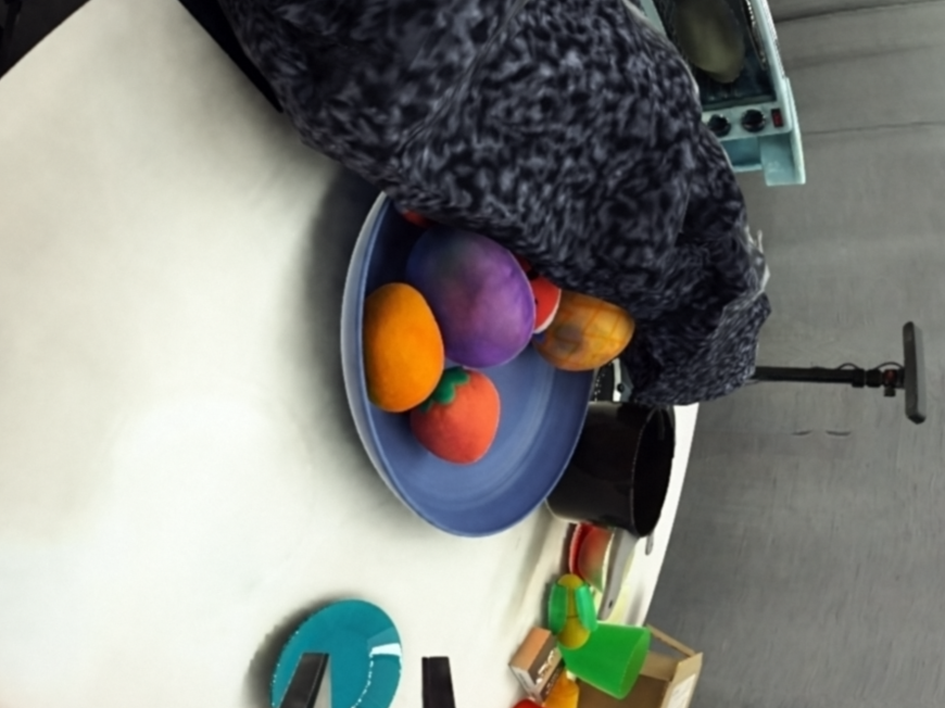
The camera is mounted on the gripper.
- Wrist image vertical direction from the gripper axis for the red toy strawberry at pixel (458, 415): up
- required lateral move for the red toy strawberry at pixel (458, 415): right
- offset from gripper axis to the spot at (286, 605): 57 mm to the left, then 40 mm down
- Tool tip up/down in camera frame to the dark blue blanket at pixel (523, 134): up
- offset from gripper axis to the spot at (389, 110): 0 mm to the right, then 172 mm up
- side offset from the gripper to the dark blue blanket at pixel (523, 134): 59 mm to the right
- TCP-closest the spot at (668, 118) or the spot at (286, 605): the spot at (286, 605)
